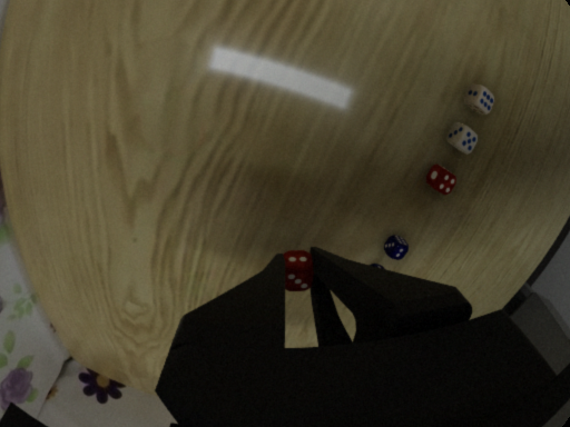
From the point at [244, 89] to the red die at [443, 186] it is 123 mm.
In this image, the depth of the blue die at [399, 246] is roughly 149 mm.
The point at [157, 208] sits deeper in the scene than the point at [215, 19], by 51 mm.
In this image, the depth of the red die at [443, 186] is roughly 127 mm.
The white die at [463, 135] has a depth from the camera of 112 mm.
The distance from the camera to the point at [244, 89] is 113 mm.
From the viewpoint of this photo, the point at [100, 190] is 136 mm away.
